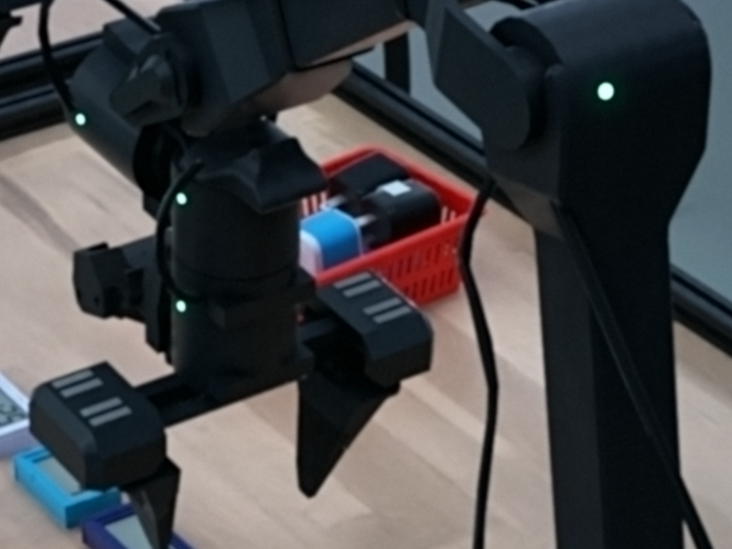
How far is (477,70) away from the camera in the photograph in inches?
46.36

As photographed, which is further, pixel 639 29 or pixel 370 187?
pixel 370 187

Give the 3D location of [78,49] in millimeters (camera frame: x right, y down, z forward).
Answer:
(-188, -148, 2155)

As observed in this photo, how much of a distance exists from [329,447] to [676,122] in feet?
1.290

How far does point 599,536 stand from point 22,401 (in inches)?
23.80

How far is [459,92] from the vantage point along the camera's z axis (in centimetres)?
119.2

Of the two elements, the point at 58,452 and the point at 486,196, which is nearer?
the point at 486,196

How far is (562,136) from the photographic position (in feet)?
3.800

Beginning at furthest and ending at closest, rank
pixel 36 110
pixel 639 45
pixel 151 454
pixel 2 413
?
1. pixel 36 110
2. pixel 2 413
3. pixel 151 454
4. pixel 639 45

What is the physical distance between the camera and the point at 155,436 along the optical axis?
144.4 centimetres

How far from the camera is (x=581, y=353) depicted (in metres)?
1.214

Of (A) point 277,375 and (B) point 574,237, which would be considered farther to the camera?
(A) point 277,375

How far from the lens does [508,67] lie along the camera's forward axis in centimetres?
116.1

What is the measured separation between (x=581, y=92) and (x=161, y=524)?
0.417 m

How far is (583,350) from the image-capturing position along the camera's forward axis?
47.73 inches

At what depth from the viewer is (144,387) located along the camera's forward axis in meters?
1.470

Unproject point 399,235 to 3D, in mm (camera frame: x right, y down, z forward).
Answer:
(19, -22, 1862)

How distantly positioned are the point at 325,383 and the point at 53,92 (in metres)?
0.630

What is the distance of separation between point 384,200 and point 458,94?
672mm

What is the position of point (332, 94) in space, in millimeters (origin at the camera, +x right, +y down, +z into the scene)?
(-22, -116, 2128)

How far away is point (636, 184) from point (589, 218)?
0.022 meters

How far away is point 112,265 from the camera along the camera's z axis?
1.495m

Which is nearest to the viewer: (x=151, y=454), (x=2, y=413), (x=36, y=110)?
(x=151, y=454)
